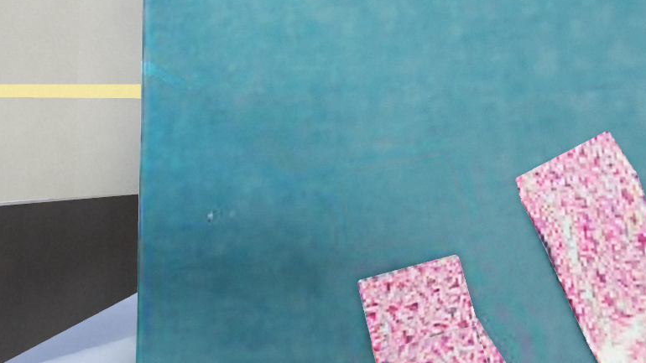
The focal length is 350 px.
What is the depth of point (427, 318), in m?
0.287
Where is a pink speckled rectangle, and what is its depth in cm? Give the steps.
Position in the image: (571, 201)
Opposite edges: (534, 225), (635, 174)
Apparent size = sqrt((635 - 534)**2 + (225 - 174)**2) = 113 px
True size ~ 9.7 cm
Depth = focal length * true size / apparent size = 350 * 9.7 / 113 = 30.0 cm
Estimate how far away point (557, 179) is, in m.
0.299
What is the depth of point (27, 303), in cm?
34.2
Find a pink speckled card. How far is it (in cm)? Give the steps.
Position in the image: (407, 298)
Opposite edges: (365, 316), (467, 289)
Apparent size = sqrt((467 - 365)**2 + (316 - 289)**2) = 106 px
True size ~ 8.6 cm
Depth = focal length * true size / apparent size = 350 * 8.6 / 106 = 28.4 cm
